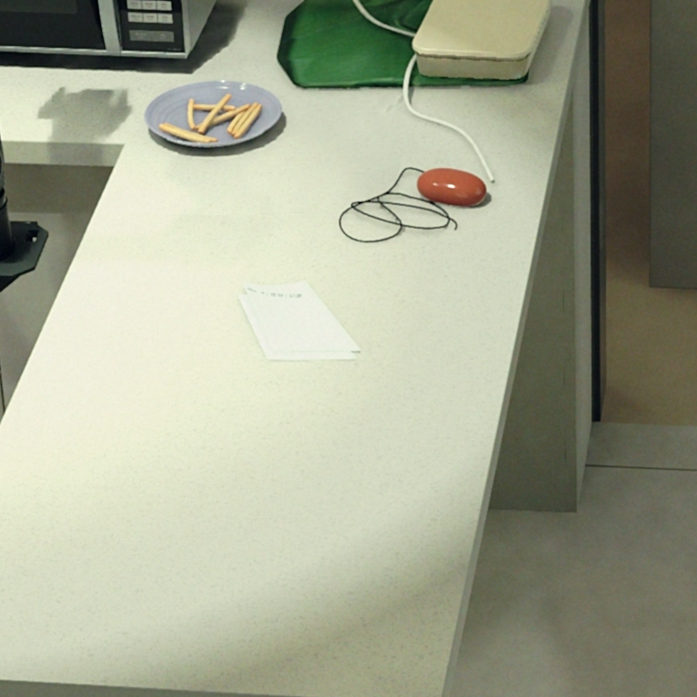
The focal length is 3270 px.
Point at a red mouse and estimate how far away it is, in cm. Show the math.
Location: (438, 184)
Opposite edges: (417, 180), (486, 194)
Size in pixels = sqrt((486 - 417)**2 + (194 - 180)**2) = 70 px
Real size ~ 9.8 cm
Depth = focal length * real size / size in pixels = 3270 * 9.8 / 70 = 457.8 cm
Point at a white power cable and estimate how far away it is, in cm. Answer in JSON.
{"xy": [409, 70], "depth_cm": 472.3}
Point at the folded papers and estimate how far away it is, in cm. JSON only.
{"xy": [281, 331], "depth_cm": 414.5}
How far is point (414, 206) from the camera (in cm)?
440.5
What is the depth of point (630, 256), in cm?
592.2
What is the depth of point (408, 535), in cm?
374.6
